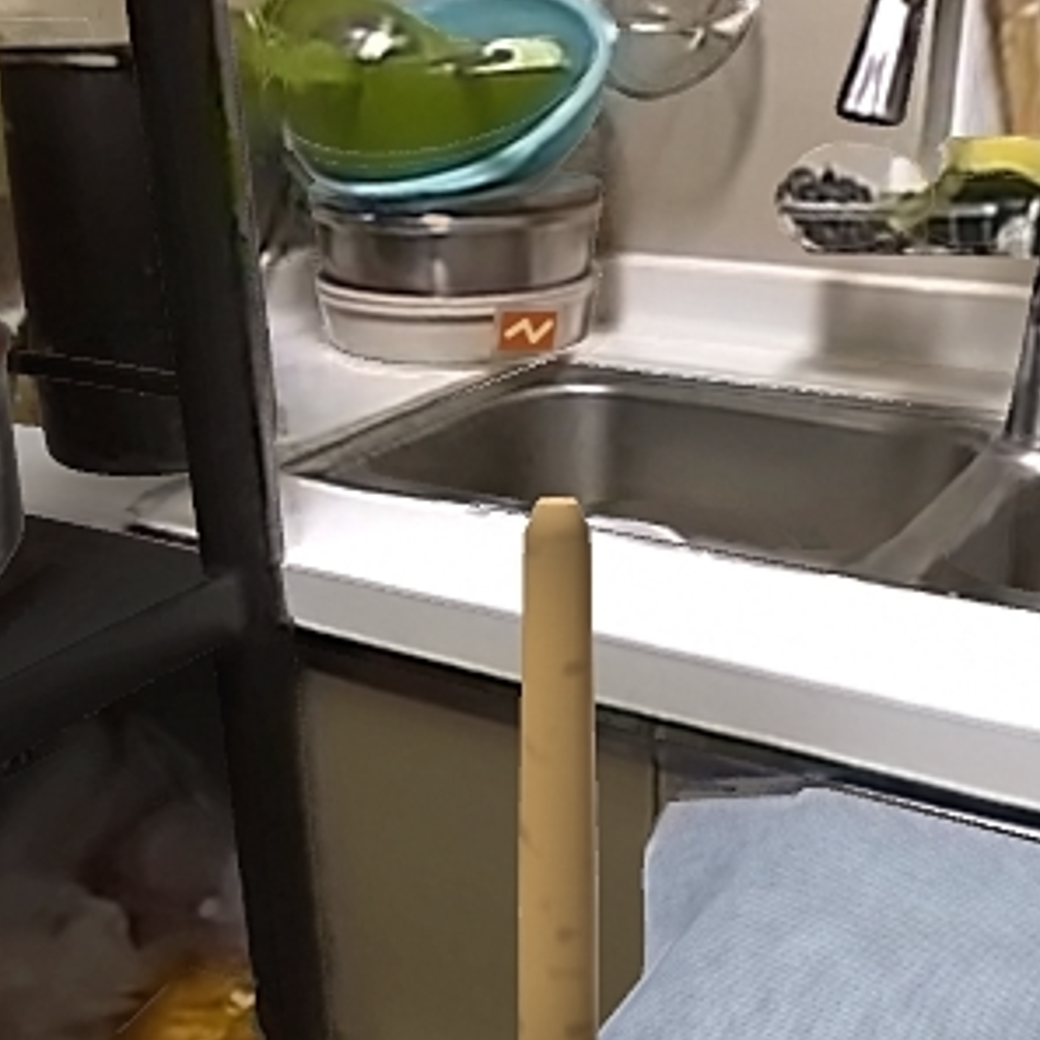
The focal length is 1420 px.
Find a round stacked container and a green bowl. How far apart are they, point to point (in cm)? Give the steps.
Round stacked container: pixel (411, 302), depth ≈ 110.3 cm
Green bowl: pixel (481, 99), depth ≈ 101.8 cm
Gap in the image plane ≈ 13.7 cm
Depth gap = 110.3 - 101.8 = 8.5 cm
Distance = sqrt(gap in the image plane^2 + depth gap^2) = sqrt(13.7^2 + 8.5^2) = 16.1 cm
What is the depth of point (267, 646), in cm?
76.3
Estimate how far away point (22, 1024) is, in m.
0.810
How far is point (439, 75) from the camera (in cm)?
103.8
